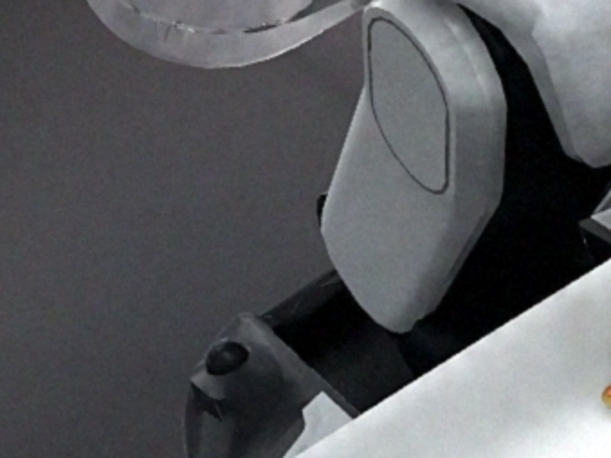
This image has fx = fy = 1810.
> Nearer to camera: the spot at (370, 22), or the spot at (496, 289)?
spot at (370, 22)
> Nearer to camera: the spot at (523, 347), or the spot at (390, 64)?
spot at (523, 347)
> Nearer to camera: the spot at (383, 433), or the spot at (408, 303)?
spot at (383, 433)
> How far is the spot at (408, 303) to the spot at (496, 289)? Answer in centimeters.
10
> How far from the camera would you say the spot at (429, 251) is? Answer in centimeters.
138
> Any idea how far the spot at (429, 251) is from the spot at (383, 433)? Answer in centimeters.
38
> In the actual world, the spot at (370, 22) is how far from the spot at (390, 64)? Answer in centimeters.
3
